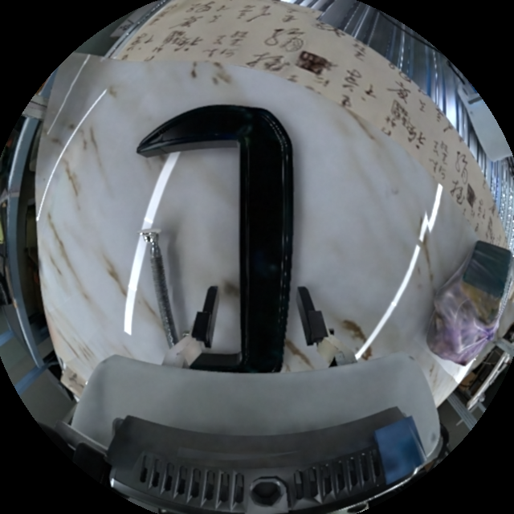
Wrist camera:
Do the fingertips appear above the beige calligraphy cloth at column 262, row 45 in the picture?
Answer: no
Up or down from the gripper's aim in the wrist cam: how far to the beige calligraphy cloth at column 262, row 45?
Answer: 269 mm up
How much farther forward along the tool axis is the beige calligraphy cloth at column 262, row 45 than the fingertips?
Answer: 80 mm
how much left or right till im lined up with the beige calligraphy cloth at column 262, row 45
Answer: 7 mm to the right
